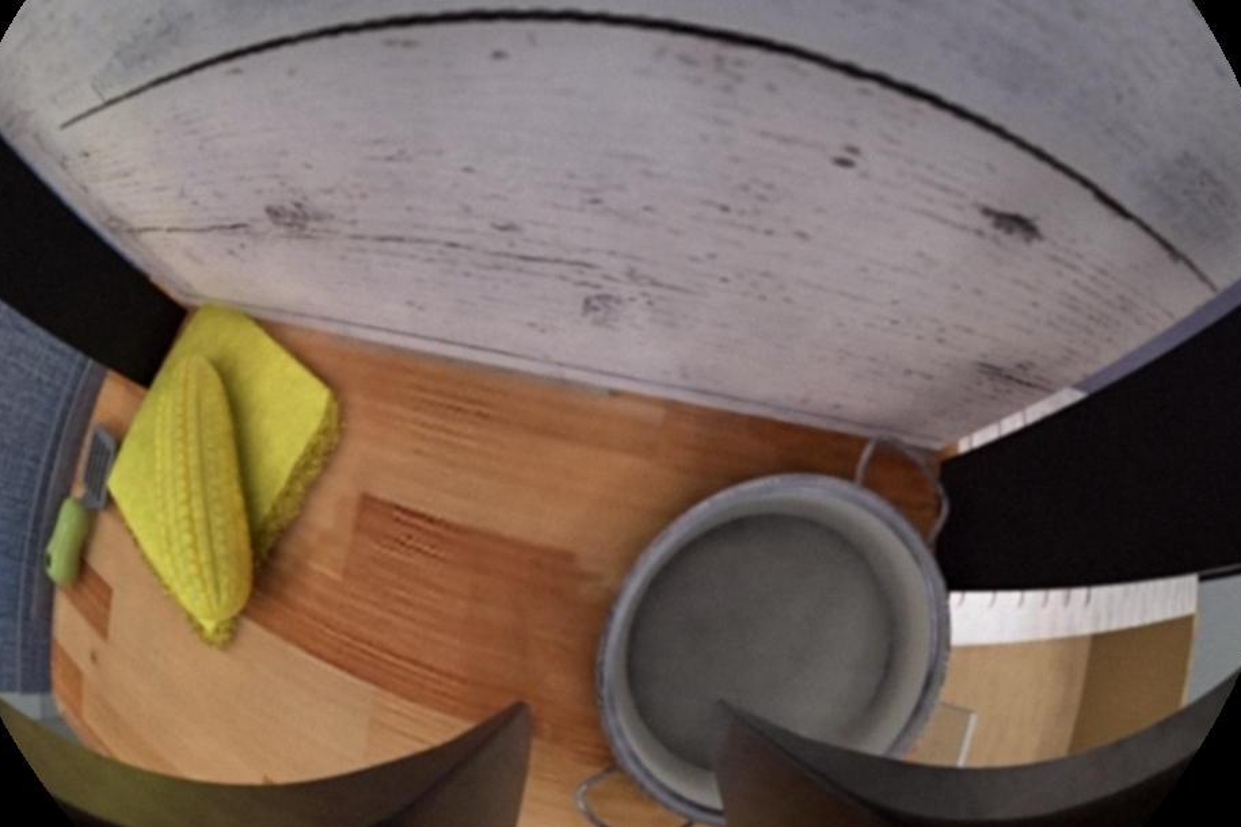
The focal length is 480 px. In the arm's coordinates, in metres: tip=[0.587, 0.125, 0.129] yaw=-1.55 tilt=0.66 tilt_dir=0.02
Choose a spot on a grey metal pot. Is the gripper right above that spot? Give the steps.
Grey metal pot: pixel (766, 635)
Spot straight below the gripper: (618, 683)
Error right in the image ≈ 0.044 m
Error up in the image ≈ 0.011 m
Image right, in the arm's axes = (cos(yaw), sin(yaw)) = (cos(-1.55), sin(-1.55)) = (0.021, -1.000)
Image up, in the arm's axes = (-sin(yaw), cos(yaw)) = (1.000, 0.021)
Move = error right × image right + error up × image up = 0.044 × (0.021, -1.000) + 0.011 × (1.000, 0.021) = (0.012, -0.044) m
Target = tip + move = (0.587, 0.125) + (0.012, -0.044) = (0.599, 0.081) m
Length of the move = √(0.012² + (-0.044)²) = 0.046 m
Lined up (within 0.02 m)? 0.046 ≥ 0.02, so no
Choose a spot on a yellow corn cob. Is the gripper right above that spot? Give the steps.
Yellow corn cob: pixel (216, 509)
Spot straight below the gripper: (618, 683)
Error right in the image ≈ -0.123 m
Error up in the image ≈ 0.040 m
Image right, in the arm's axes = (cos(yaw), sin(yaw)) = (cos(-1.55), sin(-1.55)) = (0.021, -1.000)
Image up, in the arm's axes = (-sin(yaw), cos(yaw)) = (1.000, 0.021)
Move = error right × image right + error up × image up = -0.123 × (0.021, -1.000) + 0.040 × (1.000, 0.021) = (0.037, 0.124) m
Target = tip + move = (0.587, 0.125) + (0.037, 0.124) = (0.624, 0.249) m
Length of the move = √(0.037² + 0.124²) = 0.129 m
Lined up (within 0.02 m)? 0.129 ≥ 0.02, so no
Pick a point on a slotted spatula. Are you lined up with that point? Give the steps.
Slotted spatula: pixel (96, 453)
Spot straight below the gripper: (618, 683)
Error right in the image ≈ -0.251 m
Error up in the image ≈ 0.051 m
Image right, in the arm's axes = (cos(yaw), sin(yaw)) = (cos(-1.55), sin(-1.55)) = (0.021, -1.000)
Image up, in the arm's axes = (-sin(yaw), cos(yaw)) = (1.000, 0.021)
Move = error right × image right + error up × image up = -0.251 × (0.021, -1.000) + 0.051 × (1.000, 0.021) = (0.046, 0.252) m
Target = tip + move = (0.587, 0.125) + (0.046, 0.252) = (0.633, 0.377) m
Length of the move = √(0.046² + 0.252²) = 0.256 m
Lined up (within 0.02 m)? 0.256 ≥ 0.02, so no
